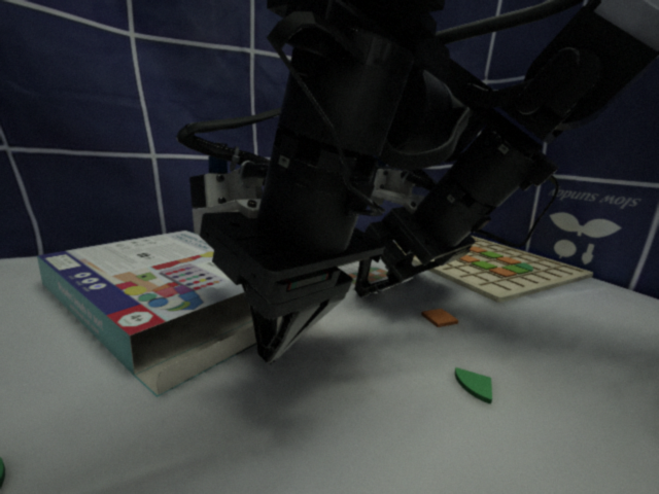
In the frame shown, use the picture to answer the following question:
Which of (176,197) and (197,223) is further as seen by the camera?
(176,197)

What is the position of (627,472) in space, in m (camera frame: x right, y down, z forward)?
(0.162, 0.123, 0.179)

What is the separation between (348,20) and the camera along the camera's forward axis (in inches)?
5.21

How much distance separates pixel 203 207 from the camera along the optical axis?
9.65 inches

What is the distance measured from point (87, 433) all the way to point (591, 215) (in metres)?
0.607

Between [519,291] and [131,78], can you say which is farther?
[131,78]

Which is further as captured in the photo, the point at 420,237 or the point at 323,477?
the point at 420,237

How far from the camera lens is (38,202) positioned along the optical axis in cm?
41.9

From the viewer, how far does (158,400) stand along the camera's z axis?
208 millimetres

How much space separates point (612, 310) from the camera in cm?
37.8

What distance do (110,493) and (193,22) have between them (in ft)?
1.683

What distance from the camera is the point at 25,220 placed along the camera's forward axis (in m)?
0.427

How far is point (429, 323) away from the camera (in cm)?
32.3

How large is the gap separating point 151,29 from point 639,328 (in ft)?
2.196

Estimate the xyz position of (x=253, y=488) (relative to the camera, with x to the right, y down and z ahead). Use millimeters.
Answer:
(-37, 117, 159)

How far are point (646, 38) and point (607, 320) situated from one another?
0.274 m

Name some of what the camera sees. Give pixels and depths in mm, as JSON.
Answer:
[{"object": "green quarter circle tile", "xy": [482, 388], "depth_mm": 230}, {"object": "wooden grid board", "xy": [557, 275], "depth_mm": 461}, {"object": "orange square tile", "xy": [443, 320], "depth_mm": 321}]

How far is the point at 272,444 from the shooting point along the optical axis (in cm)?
18.3
